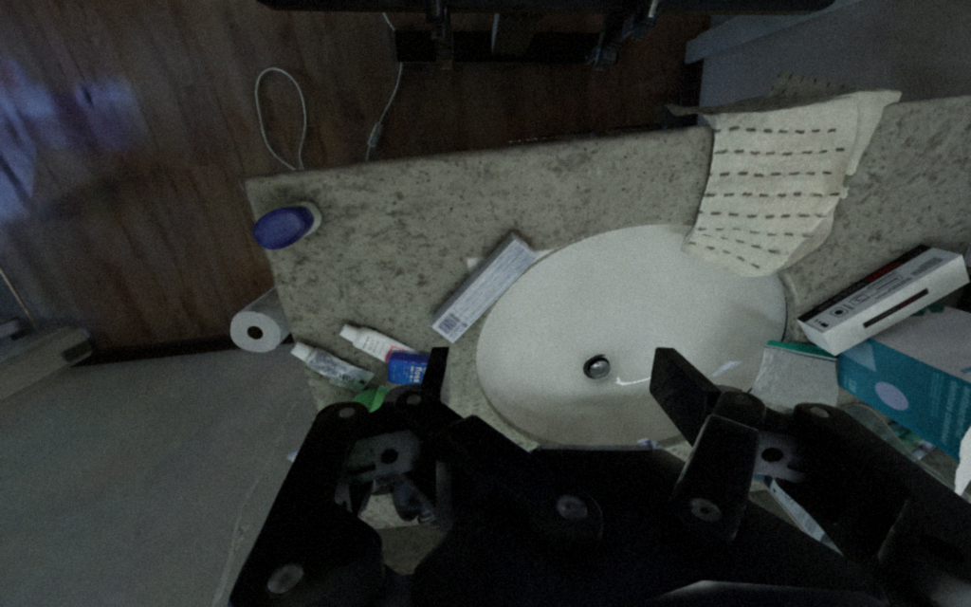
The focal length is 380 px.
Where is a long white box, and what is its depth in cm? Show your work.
Position in the image: (925, 278)
Edges: (871, 273), (898, 321)
Span in pixels = √((898 − 871)² + (321 − 273)²) = 55 px
Actual span ≈ 6.2 cm
Depth = focal length × actual span / span in pixels = 380 × 6.2 / 55 = 42.8 cm
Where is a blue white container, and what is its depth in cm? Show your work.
Position in the image: (275, 225)
Edges: (256, 240), (317, 209)
Span in pixels = √((317 − 256)² + (240 − 209)²) = 68 px
Actual span ≈ 6.6 cm
Depth = focal length × actual span / span in pixels = 380 × 6.6 / 68 = 36.9 cm
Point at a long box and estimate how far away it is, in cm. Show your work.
Position in the image: (449, 317)
Edges: (439, 332), (526, 243)
Span in pixels = √((526 − 439)² + (332 − 243)²) = 124 px
Actual span ≈ 14.5 cm
Depth = focal length × actual span / span in pixels = 380 × 14.5 / 124 = 44.4 cm
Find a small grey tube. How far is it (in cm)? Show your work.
Position in the image: (355, 381)
Edges: (308, 355), (367, 383)
Span in pixels = √((367 − 308)² + (383 − 355)²) = 65 px
Actual span ≈ 8.4 cm
Depth = focal length × actual span / span in pixels = 380 × 8.4 / 65 = 49.1 cm
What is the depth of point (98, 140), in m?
1.146
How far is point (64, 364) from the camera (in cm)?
131.8
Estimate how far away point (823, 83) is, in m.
0.481
